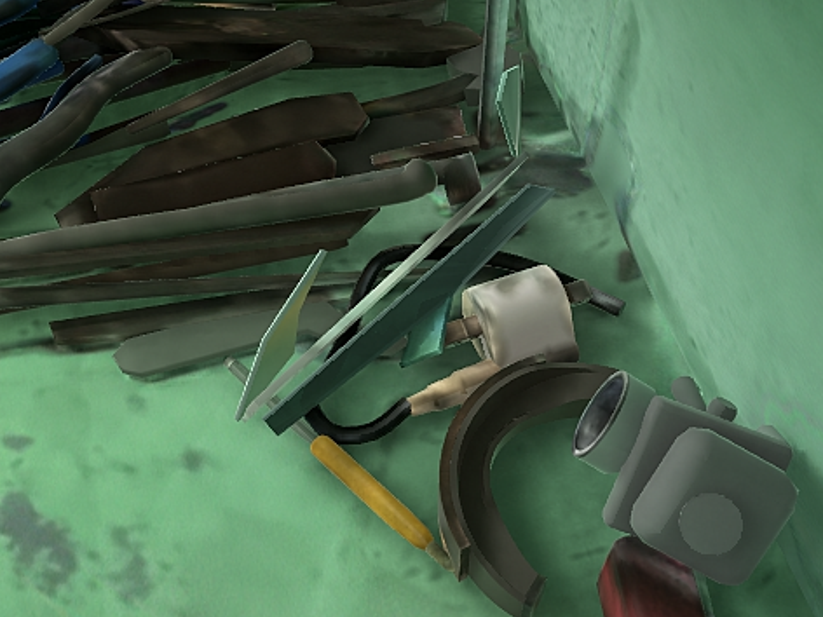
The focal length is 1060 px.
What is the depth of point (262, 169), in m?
0.52
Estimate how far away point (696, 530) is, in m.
0.35
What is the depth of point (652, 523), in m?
0.36
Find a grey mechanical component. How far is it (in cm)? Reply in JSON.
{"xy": [708, 504], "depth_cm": 35.0}
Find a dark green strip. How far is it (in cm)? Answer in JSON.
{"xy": [421, 318], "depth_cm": 46.4}
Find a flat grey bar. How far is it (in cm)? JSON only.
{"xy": [171, 342], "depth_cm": 47.1}
